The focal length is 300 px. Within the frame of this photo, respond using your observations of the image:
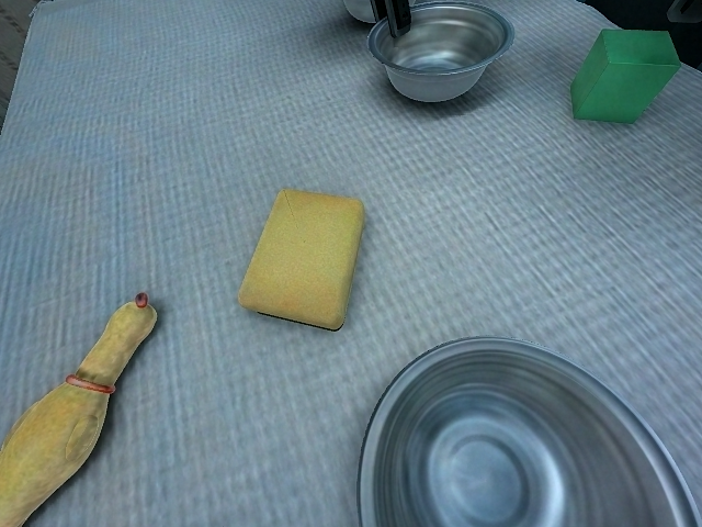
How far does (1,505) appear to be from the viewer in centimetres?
15.3

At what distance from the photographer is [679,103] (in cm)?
28.5

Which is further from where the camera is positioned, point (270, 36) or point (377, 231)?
point (270, 36)

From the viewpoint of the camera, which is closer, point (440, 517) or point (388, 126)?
point (440, 517)

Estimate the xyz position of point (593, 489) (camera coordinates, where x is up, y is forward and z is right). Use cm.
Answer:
(-10.9, 14.7, 11.8)

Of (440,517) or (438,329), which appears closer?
(440,517)

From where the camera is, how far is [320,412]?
0.186 m

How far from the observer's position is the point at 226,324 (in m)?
0.217

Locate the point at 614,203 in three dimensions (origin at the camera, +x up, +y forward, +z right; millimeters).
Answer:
(47, 239, 208)

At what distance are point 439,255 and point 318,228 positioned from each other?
3.65 inches

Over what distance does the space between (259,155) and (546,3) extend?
1.362 feet

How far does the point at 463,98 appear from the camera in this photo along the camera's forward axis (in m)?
0.313

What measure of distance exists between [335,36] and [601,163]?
0.337 meters

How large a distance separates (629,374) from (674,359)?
0.100 ft

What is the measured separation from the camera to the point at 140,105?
1.152 feet

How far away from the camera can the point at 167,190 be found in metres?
0.284

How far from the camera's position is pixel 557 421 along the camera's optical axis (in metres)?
0.160
